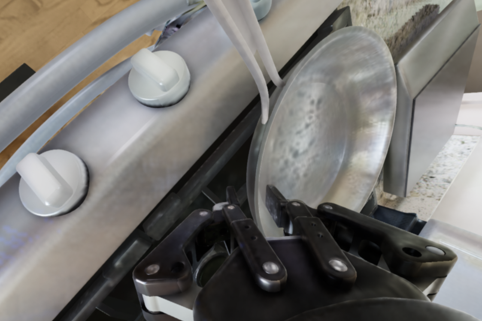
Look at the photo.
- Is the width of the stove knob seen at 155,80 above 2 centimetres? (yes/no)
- yes
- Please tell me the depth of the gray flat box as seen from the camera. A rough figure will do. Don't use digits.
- thirty-eight centimetres
